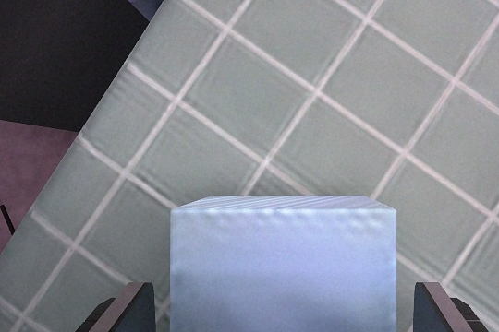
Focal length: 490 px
Which way is point (7, 65) from the gripper, left or right? Tell me briefly.
To grasp point (7, 65), the jaws have to slide left.
Does point (4, 39) lie left or right of the jaws? Tell me briefly.
In this image, point (4, 39) sits on the gripper's left.
Right or left: which way to slide the gripper toward point (241, 195)? Tell me briefly.
Point (241, 195) lies to the gripper's left.
Can you tell how far point (4, 39) is from the camera? Tell me briefly.
The camera depth at point (4, 39) is 334 millimetres.
How far should the end effector advance along its axis to be level with point (241, 195)? Answer in a sentence.
Measured along the approach axis, the fingertips are short of point (241, 195) by 53 millimetres.
